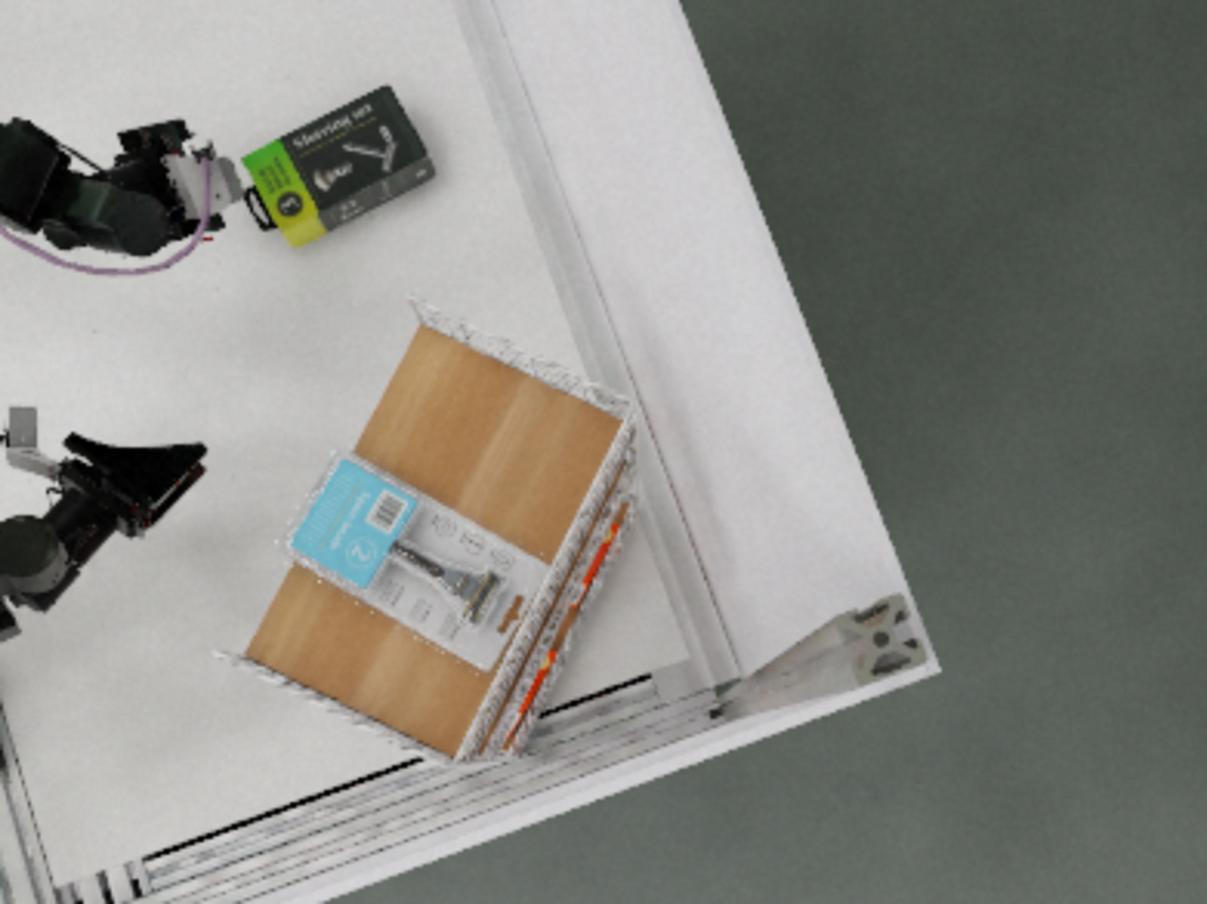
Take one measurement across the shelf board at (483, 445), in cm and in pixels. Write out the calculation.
Physical size ≈ 11.7 cm
Opposite edges: (455, 502), (521, 370)
Apparent size = √((521 − 455)² + (502 − 370)²) = 148 px
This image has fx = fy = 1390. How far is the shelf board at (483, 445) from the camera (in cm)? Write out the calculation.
Distance = focal length × physical size / apparent size = 1390 × 11.7 / 148 = 109.9 cm
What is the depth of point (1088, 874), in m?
2.197
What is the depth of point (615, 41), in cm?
79.6
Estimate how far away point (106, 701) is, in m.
1.469
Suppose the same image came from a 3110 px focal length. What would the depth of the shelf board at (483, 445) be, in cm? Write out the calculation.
Distance = focal length × physical size / apparent size = 3110 × 11.7 / 148 = 245.9 cm
